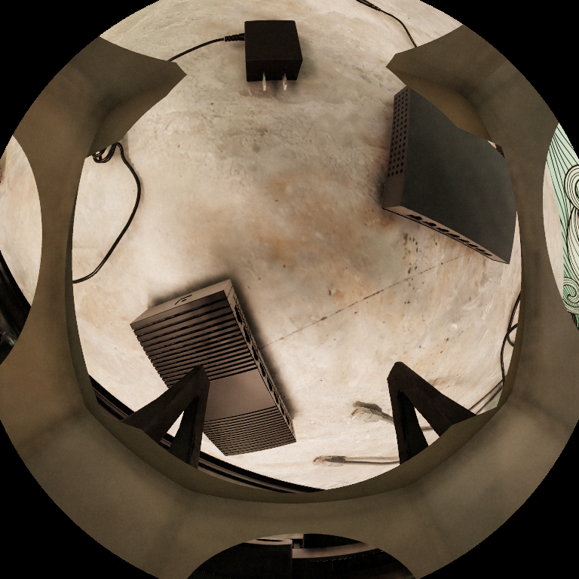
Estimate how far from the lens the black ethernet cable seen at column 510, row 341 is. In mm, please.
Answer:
~208 mm
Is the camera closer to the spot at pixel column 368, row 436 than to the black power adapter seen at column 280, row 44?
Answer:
no
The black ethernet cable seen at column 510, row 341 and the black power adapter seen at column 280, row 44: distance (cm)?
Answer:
~43.8 cm
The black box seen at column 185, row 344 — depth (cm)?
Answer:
~11.5 cm
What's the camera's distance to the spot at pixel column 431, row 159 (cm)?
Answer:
~10.3 cm
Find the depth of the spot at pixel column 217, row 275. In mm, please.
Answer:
~134 mm
